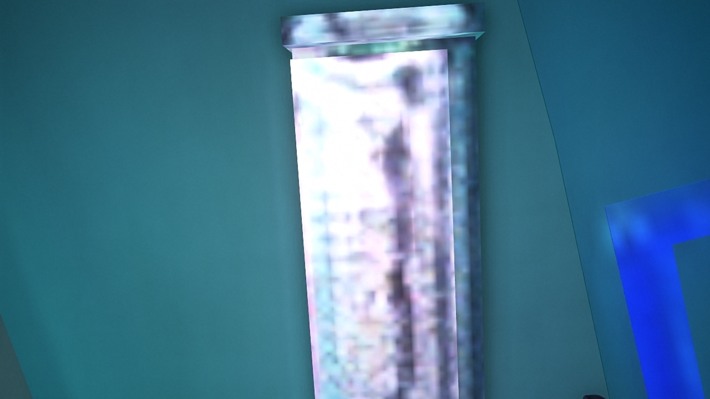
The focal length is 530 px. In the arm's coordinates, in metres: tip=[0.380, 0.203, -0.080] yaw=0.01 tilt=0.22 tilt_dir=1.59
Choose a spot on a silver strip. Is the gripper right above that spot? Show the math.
Silver strip: pixel (424, 270)
Where the gripper would land: below the image
Error right in the image ≈ 0.004 m
Error up in the image ≈ 0.029 m
Image right, in the arm's axes = (cos(yaw), sin(yaw)) = (cos(0.01), sin(0.01)) = (1.000, 0.010)
Image up, in the arm's axes = (-sin(yaw), cos(yaw)) = (-0.010, 1.000)
Move = error right × image right + error up × image up = 0.004 × (1.000, 0.010) + 0.029 × (-0.010, 1.000) = (0.004, 0.029) m
Target = tip + move = (0.380, 0.203) + (0.004, 0.029) = (0.384, 0.232) m
Length of the move = √(0.004² + 0.029²) = 0.029 m
Lined up (within 0.02 m)? 0.029 ≥ 0.02, so no
